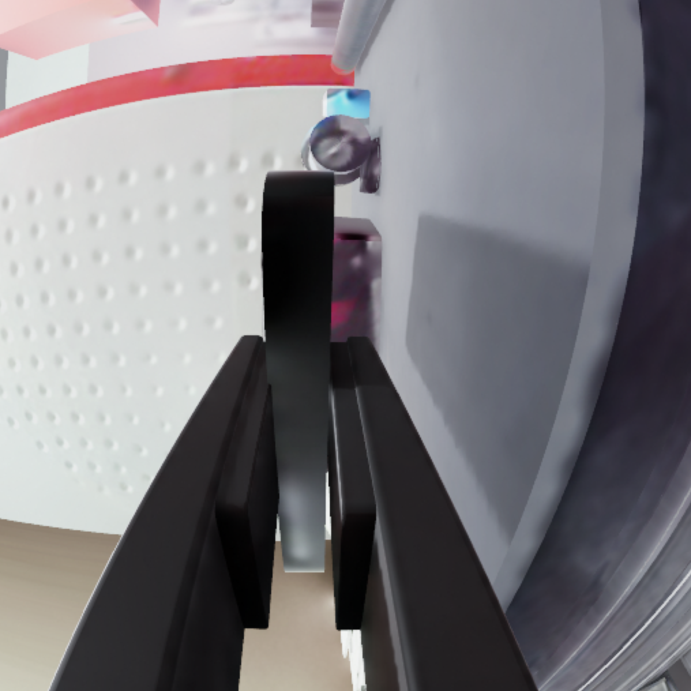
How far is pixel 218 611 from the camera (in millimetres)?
30

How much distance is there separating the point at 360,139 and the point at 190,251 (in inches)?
11.97

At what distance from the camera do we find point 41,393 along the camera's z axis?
1.816ft

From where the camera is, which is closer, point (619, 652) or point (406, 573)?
point (406, 573)

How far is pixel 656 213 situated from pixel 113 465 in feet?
2.494

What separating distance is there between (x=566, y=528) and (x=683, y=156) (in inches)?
4.33

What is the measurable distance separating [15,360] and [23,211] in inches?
9.66

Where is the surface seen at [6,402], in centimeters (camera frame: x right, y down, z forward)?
(-60.2, 8.8, 55.1)

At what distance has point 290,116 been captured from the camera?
1.494ft

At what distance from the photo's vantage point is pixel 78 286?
502mm

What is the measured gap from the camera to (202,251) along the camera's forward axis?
0.507 m

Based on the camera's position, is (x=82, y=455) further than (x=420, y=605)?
Yes

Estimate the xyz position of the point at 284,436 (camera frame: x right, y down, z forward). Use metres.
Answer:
(-0.009, 0.013, 0.059)

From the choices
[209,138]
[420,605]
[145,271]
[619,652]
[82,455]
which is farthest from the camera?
[82,455]

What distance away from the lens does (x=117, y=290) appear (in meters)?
0.512

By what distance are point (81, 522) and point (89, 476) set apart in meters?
0.148

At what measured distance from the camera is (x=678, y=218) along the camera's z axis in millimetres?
72

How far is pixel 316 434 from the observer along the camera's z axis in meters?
0.059

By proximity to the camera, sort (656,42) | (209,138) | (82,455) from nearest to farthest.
(656,42) < (209,138) < (82,455)

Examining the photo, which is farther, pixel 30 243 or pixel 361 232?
pixel 30 243

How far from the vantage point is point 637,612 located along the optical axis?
0.541ft

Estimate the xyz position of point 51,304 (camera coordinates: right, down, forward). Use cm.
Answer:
(-43.8, -7.0, 50.5)

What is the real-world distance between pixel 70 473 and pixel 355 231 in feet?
2.226
